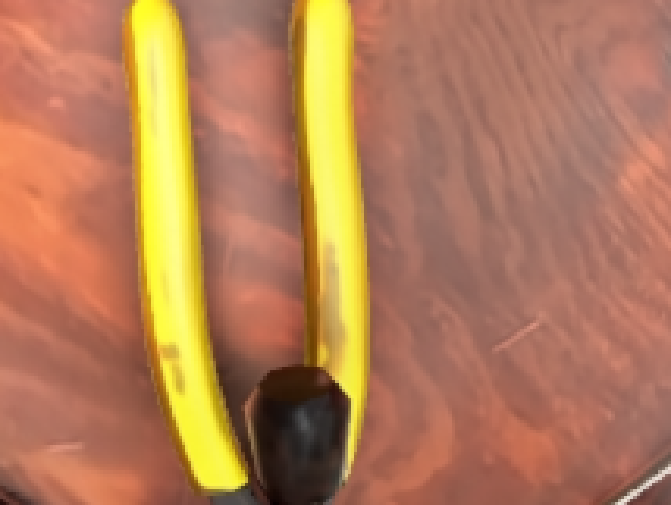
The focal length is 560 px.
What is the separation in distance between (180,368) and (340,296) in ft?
0.130

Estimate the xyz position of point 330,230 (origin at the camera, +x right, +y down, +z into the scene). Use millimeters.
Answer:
(-1, -5, 116)

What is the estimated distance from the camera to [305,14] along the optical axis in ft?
0.346

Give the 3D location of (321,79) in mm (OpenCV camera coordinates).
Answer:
(-2, -35, 109)

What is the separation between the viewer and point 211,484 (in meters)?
0.129

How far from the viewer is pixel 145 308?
0.117m

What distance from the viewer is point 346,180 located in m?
0.114

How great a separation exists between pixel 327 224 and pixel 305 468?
0.170 ft

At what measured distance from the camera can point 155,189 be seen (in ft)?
0.363

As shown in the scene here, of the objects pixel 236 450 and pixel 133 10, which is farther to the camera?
pixel 236 450

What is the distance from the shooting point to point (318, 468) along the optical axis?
0.084 metres

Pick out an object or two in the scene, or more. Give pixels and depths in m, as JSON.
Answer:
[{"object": "yellow handled pliers", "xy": [155, 221], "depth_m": 0.112}]

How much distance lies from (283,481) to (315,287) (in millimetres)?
46

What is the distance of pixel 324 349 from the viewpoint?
0.402 feet

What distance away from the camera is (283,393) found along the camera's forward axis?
0.084 metres

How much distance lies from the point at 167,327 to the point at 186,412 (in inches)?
0.86
